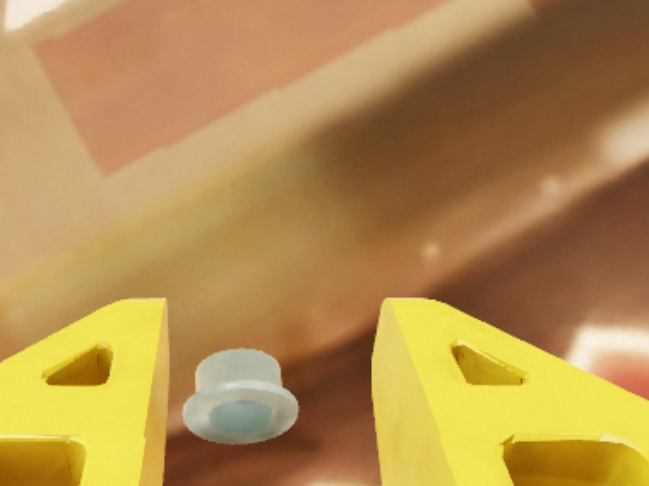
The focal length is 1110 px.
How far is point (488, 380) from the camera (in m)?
0.094
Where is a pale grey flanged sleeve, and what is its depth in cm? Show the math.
Pixel: (233, 384)
Endpoints: (190, 397), (294, 397)
Apparent size = 294 - 190 = 104 px
True size ≈ 1.1 cm
Distance from the camera = focal length * true size / apparent size = 1110 * 1.1 / 104 = 11.7 cm
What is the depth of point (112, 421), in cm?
8.5
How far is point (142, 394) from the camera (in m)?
0.088
